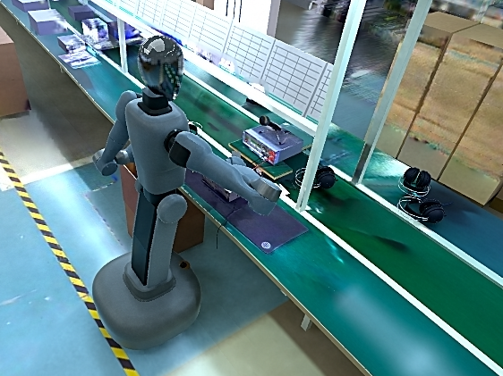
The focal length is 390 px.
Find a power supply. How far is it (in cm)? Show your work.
Pixel: (273, 153)
Endpoints: (249, 129), (292, 155)
Size in the image = √((292 - 249)² + (155 - 129)²) = 50 px
Real size ≈ 29.6 cm
Depth = focal length · real size / size in the image = 390 · 29.6 / 50 = 230.9 cm
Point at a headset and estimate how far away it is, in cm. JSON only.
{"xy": [435, 213], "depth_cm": 196.3}
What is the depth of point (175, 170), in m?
1.67
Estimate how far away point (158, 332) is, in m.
2.03
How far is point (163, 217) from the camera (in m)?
1.75
